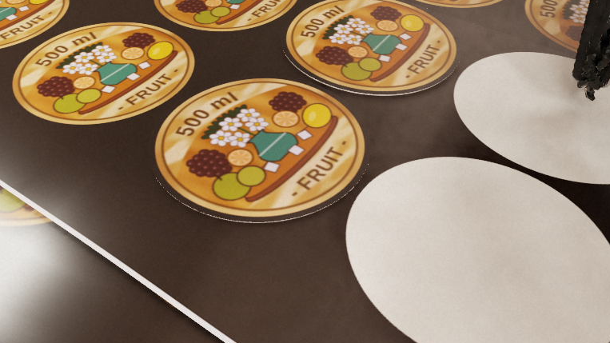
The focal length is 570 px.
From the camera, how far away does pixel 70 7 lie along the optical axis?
0.21 m

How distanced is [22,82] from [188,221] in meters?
0.08

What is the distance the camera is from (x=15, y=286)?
12.7 cm

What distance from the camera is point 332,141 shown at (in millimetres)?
163

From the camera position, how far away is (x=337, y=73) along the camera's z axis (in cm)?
18.7

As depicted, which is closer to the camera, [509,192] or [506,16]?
[509,192]

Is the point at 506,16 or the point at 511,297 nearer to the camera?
the point at 511,297

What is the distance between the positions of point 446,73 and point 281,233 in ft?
0.29

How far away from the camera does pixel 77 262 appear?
5.21 inches

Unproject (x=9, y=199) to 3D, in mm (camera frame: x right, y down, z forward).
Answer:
(-78, 7, 145)

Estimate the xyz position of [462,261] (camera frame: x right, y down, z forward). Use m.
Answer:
(0.037, 0.021, 0.136)

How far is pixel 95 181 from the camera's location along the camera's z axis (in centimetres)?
14.9

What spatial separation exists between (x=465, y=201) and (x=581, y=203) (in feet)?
0.10

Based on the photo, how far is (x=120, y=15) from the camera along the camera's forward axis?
0.688ft

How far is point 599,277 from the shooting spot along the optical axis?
0.445 feet

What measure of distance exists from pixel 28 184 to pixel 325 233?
0.08 m

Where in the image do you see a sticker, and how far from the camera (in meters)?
(253,166), 0.154 meters

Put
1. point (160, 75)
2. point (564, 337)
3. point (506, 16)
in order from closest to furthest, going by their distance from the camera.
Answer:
point (564, 337)
point (160, 75)
point (506, 16)
